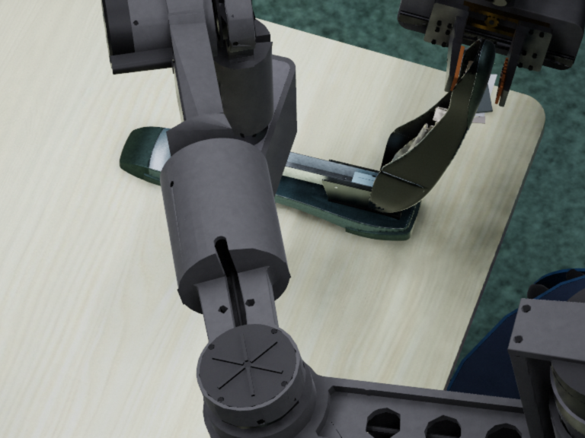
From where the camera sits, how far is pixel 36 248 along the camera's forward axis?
2.157 meters

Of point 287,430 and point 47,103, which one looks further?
point 47,103

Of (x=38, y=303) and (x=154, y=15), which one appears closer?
(x=154, y=15)

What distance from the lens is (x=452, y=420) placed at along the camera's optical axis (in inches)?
66.18

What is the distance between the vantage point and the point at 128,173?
7.198ft

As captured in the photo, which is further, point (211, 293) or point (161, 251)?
point (161, 251)

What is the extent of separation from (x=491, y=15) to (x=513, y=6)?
1.7 centimetres

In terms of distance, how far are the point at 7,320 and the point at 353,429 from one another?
509 mm

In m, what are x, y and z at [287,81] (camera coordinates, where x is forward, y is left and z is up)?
(2.006, 0.004, 0.102)

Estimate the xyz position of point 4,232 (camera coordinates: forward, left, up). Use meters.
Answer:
(2.165, 0.230, -0.011)

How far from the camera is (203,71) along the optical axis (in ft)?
5.916

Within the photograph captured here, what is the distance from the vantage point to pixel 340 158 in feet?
7.216

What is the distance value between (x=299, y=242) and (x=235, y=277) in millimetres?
434

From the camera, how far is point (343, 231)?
2.161m

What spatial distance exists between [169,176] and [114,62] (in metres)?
0.120

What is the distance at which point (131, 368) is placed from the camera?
2096 millimetres

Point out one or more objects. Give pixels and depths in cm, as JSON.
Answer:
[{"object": "stapler", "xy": [326, 196], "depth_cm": 216.0}]

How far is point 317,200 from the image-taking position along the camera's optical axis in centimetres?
215.9
